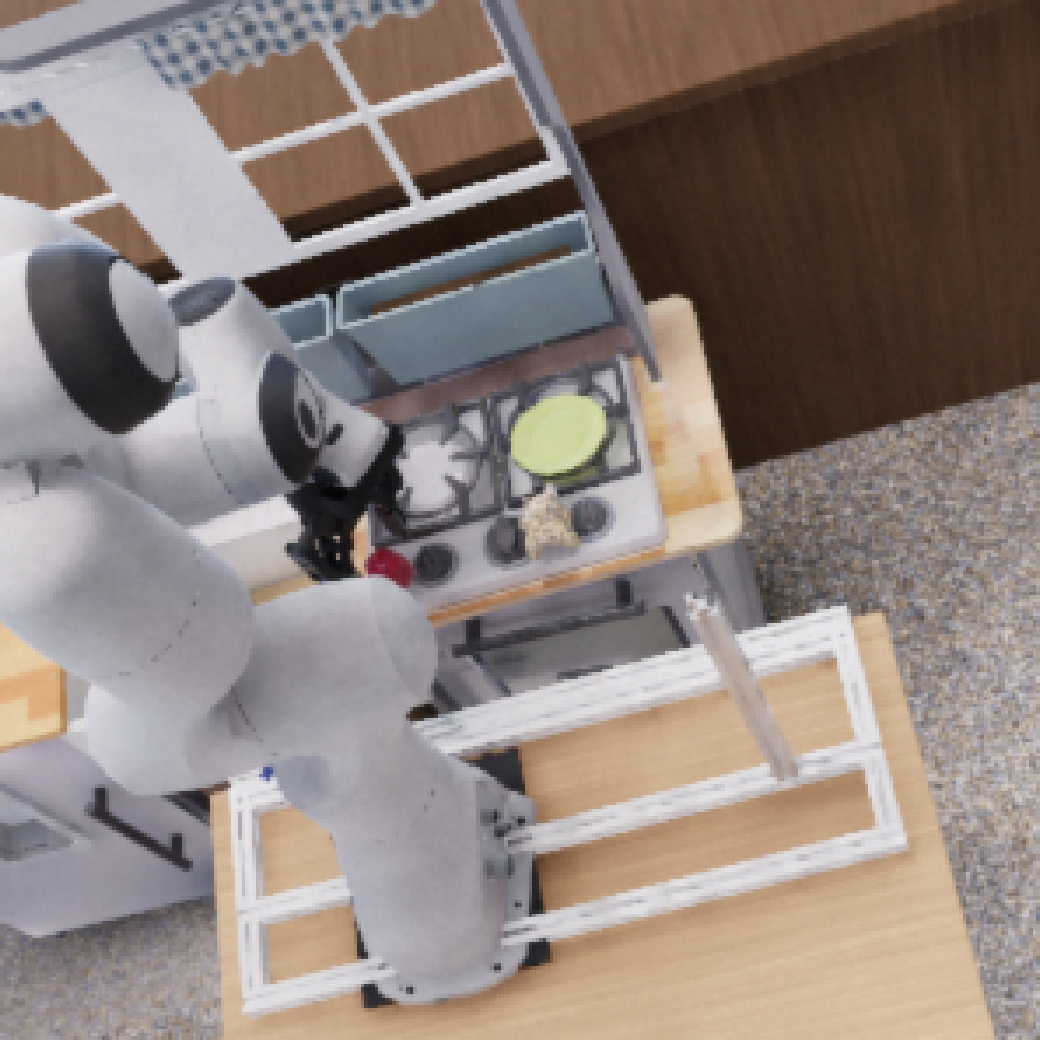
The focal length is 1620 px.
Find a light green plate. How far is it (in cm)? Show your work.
Position in the image: (544, 435)
Opposite edges: (511, 435), (601, 435)
Apparent span = 601 − 511 = 90 px
True span ≈ 9.2 cm
Distance from the camera = focal length × true span / apparent span = 1620 × 9.2 / 90 = 165.6 cm
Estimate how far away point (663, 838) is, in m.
1.419
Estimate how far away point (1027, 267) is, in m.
1.914
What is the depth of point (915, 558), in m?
2.069
